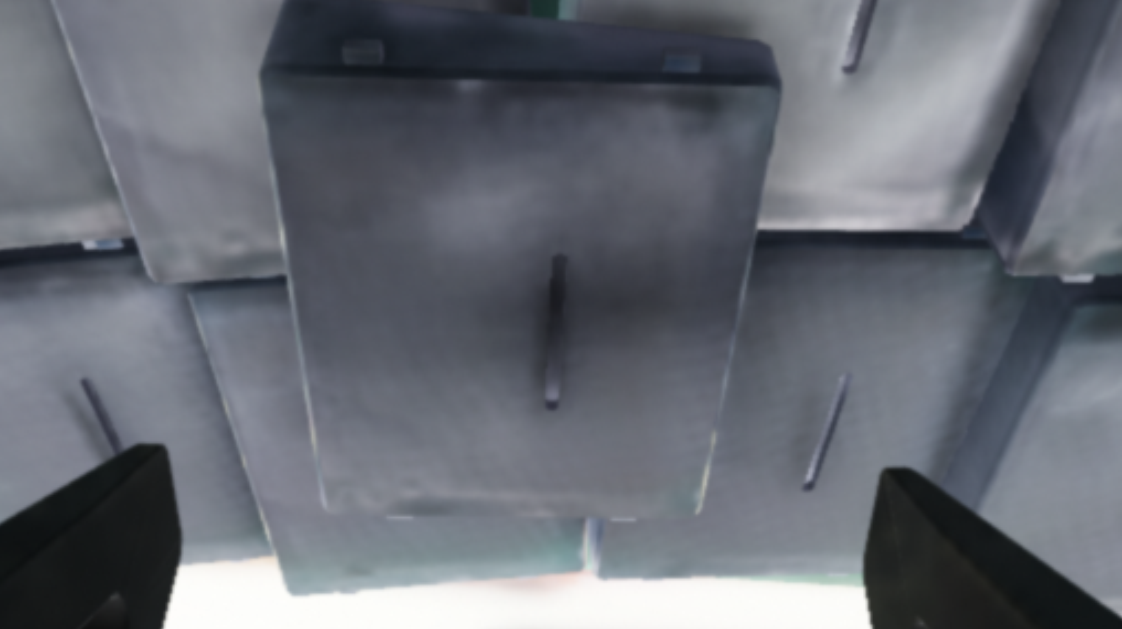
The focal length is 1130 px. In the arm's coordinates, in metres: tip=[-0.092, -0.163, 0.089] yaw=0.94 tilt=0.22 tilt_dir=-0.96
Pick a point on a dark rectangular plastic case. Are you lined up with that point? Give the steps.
Dark rectangular plastic case: at (453, 303)
Where the gripper would land: (551, 286)
Offset right in the image ≈ -0.012 m
Offset up in the image ≈ -0.002 m
Image right, in the arm's axes = (cos(yaw), sin(yaw)) = (cos(0.94), sin(0.94)) = (0.590, 0.808)
Image up, in the arm's axes = (-sin(yaw), cos(yaw)) = (-0.808, 0.590)
Move = offset right × image right + offset up × image up = -0.012 × (0.590, 0.808) + (-0.002) × (-0.808, 0.590) = (-0.005, -0.011) m
New position = tip + move = (-0.092, -0.163) + (-0.005, -0.011) = (-0.097, -0.174) m
Distance to move = √((-0.005)² + (-0.011)²) = 0.012 m
Lined up (within 0.02 m)? 0.012 < 0.02, so yes
